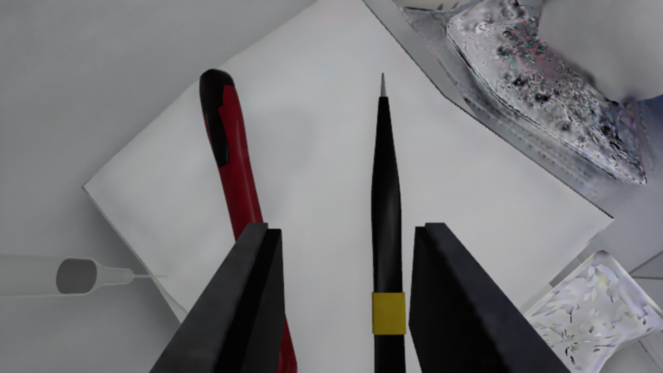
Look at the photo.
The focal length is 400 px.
Are my finger tips less than 5.5 in off from the syringe at (x=21, y=282)? Return a boolean.
=> true
The point at (x=480, y=219) sits on which side of the fingers, left or right?
=> right
Quick check: fingertips to the point at (x=318, y=147), along the approach axis, how far in inches? Leave out the unit.
=> 3.3
In the gripper's frame, what is the left/right and up/down move toward the point at (x=318, y=147) in inches?
=> left: 0.3; up: 0.4
Wrist camera view: which way, up or down, to aim the gripper at the point at (x=566, y=110)?
=> up
how far forward along the tool axis is the point at (x=480, y=219) relative to the finger tips
Use inches. Leave out the unit.
=> 2.7
is the point at (x=566, y=110) on the gripper's right side
Return a boolean.
=> true
